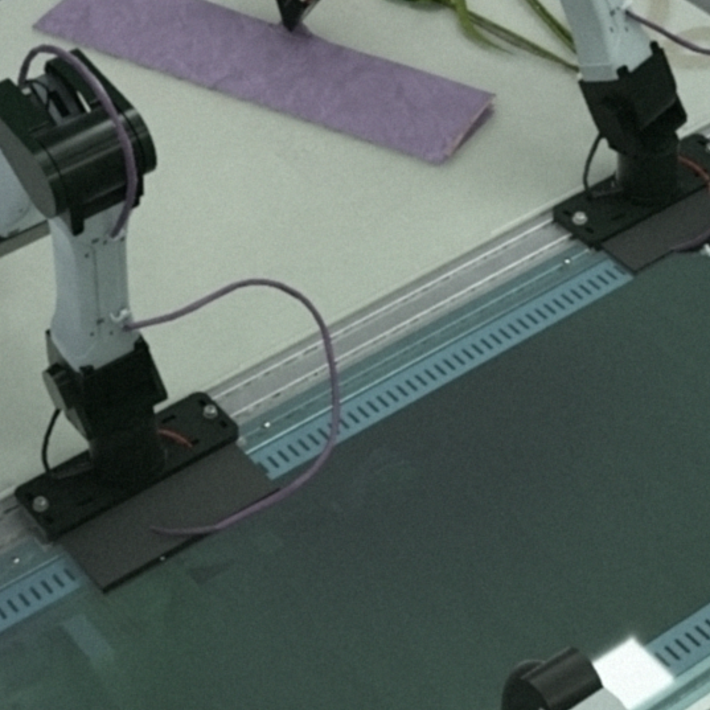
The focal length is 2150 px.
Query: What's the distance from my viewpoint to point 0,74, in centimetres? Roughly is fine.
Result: 241 centimetres
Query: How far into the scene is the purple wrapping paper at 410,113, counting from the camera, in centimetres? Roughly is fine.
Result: 228 centimetres
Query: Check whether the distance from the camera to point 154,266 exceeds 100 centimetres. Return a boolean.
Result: true
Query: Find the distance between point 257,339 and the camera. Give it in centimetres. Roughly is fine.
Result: 206 centimetres
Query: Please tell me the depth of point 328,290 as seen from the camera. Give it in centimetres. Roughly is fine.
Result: 210 centimetres
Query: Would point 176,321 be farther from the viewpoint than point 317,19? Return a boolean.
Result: false
